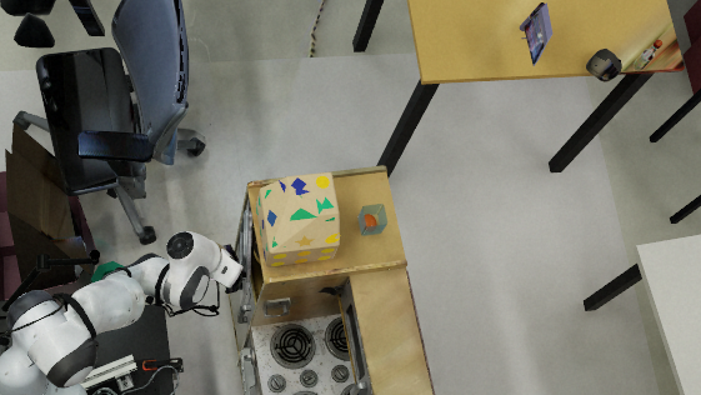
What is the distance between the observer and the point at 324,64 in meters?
4.061

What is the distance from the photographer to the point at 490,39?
3.129 meters

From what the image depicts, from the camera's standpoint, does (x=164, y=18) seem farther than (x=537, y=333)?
No

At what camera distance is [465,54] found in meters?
3.095

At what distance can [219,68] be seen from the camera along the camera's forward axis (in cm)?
397.8

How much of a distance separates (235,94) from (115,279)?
1852 mm

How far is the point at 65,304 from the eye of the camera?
84.00 inches

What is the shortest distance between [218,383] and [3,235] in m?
0.893

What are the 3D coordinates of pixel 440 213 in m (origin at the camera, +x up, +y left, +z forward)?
(-0.059, -0.339, 3.915)

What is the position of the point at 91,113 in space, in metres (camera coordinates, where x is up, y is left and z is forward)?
(0.268, 0.820, 3.258)

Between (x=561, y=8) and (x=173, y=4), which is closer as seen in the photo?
(x=173, y=4)

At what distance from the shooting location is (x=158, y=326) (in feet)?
9.404

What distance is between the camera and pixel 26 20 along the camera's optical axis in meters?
3.413

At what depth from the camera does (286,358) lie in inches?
119.35

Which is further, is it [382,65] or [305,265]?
[382,65]

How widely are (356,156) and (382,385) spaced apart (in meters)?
1.459

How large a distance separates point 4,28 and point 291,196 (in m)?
1.879
